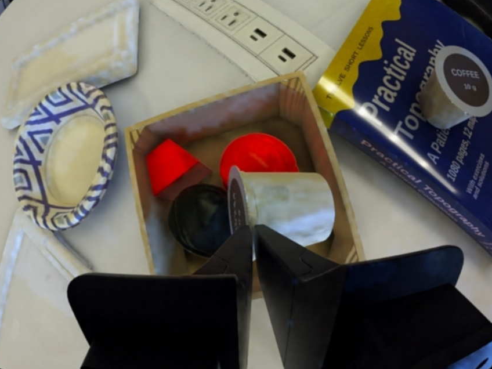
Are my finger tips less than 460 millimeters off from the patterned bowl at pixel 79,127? Yes.
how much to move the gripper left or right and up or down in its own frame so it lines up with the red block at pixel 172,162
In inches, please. Left by 1.9 inches, up by 0.5 inches.
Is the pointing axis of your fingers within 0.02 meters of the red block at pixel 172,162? No.
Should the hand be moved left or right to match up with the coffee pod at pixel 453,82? Right.
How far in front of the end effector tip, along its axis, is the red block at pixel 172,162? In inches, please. 3.5 inches.
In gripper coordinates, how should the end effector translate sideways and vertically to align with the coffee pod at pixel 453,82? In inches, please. Right by 5.0 inches, up by 3.1 inches.
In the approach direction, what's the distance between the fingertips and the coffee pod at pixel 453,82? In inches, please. 1.0 inches.
